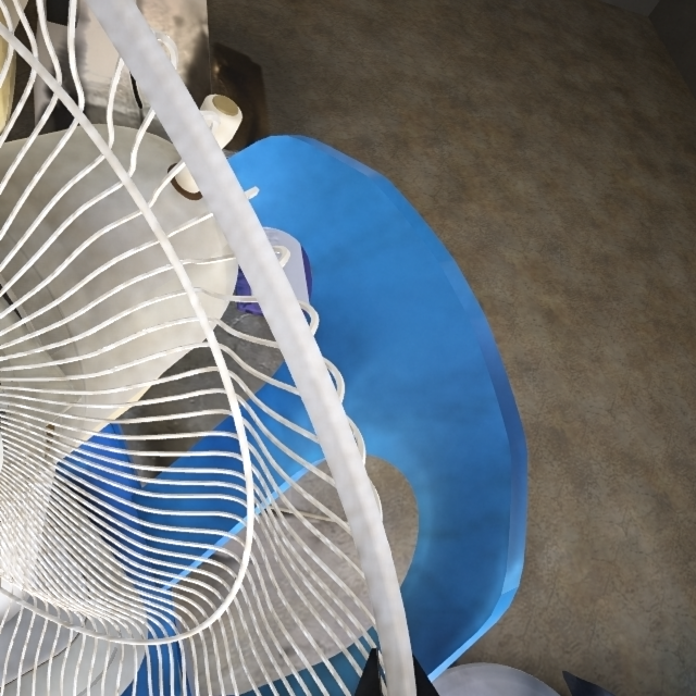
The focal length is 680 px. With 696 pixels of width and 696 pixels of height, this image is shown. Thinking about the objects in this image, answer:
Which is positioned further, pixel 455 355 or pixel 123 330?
pixel 455 355

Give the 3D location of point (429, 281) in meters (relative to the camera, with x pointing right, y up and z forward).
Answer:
(0.049, 0.040, 0.407)

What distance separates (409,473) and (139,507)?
0.215 meters

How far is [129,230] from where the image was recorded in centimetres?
24.5

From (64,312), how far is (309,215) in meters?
0.266

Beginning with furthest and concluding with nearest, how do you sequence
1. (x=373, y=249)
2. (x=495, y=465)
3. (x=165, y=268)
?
1. (x=373, y=249)
2. (x=495, y=465)
3. (x=165, y=268)

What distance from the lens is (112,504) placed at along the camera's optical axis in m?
0.622

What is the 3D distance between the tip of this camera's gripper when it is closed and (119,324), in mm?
148

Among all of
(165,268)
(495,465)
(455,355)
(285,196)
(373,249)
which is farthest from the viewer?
(285,196)

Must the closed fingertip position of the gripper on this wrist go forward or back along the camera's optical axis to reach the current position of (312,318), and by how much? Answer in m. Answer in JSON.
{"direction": "back", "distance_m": 0.037}

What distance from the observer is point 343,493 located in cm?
9.5

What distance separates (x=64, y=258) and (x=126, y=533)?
1.486 ft

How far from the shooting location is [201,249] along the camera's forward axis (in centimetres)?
27.5

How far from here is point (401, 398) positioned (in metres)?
0.413

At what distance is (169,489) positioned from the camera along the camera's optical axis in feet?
1.948

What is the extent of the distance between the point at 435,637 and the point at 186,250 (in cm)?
23.7

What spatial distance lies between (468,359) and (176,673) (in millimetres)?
382

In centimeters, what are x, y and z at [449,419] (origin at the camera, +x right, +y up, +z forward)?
(5.8, -4.1, 38.8)

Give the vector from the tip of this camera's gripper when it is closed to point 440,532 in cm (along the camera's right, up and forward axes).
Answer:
(4.3, -3.9, 23.4)

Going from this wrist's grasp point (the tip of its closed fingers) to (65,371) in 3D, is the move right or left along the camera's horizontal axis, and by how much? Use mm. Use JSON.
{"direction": "left", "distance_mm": 99}

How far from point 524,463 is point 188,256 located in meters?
0.206

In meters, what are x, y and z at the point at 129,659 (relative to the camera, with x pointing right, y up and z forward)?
(-0.160, -0.229, 0.498)

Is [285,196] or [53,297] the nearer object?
[53,297]

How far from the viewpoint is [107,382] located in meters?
0.239

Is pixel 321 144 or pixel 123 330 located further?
pixel 321 144

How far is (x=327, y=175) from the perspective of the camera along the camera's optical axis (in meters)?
0.450

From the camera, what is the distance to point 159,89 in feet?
0.253
